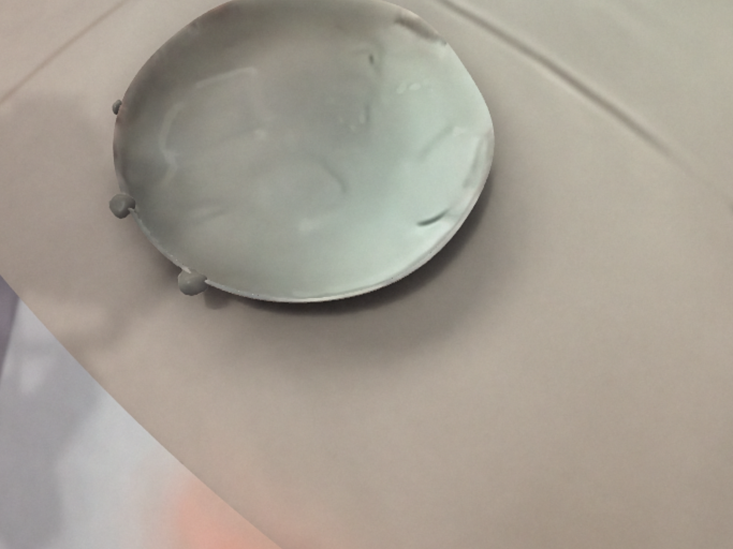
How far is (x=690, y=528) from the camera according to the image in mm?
180

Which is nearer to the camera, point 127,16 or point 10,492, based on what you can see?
point 10,492

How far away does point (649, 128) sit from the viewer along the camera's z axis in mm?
247

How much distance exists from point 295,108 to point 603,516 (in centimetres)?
20.3

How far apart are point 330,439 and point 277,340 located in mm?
40

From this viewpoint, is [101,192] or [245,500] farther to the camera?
[101,192]

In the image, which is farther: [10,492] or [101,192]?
[101,192]

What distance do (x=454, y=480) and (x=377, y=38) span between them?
193 mm

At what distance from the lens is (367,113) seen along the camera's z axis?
0.742 feet

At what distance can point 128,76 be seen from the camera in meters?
0.238

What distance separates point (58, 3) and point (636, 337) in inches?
13.47

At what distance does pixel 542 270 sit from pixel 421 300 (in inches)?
2.05

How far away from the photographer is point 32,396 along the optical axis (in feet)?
0.595

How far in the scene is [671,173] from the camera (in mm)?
238

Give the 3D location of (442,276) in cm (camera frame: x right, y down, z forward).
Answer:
(2.9, 0.1, 21.1)

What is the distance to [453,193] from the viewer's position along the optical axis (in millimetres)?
210

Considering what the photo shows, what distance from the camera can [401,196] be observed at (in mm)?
210

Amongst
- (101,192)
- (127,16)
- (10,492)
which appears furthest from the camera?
(127,16)

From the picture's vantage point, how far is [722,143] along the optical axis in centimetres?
25.0

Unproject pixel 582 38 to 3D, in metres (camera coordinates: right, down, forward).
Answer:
(0.117, -0.128, 0.267)

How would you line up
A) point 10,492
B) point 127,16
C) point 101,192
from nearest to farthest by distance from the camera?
point 10,492 → point 101,192 → point 127,16

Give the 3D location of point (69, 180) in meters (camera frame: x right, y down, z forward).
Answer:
(-0.130, -0.042, 0.216)

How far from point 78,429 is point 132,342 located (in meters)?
0.039
